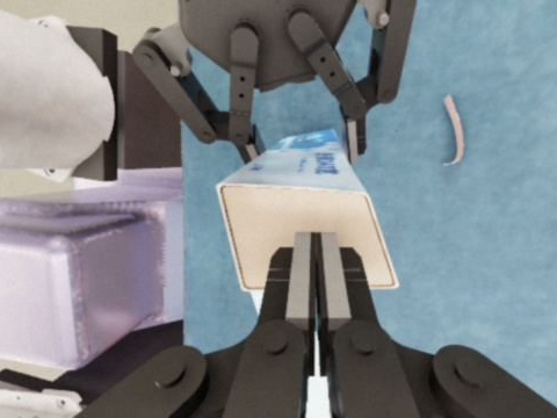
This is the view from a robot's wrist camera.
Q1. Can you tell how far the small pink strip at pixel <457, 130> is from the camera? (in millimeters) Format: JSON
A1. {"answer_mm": 265}

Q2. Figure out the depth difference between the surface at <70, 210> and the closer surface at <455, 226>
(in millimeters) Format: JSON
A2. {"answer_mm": 221}

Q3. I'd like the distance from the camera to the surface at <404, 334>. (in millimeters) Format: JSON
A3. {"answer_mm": 323}

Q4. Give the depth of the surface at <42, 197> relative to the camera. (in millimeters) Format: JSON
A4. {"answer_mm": 557}

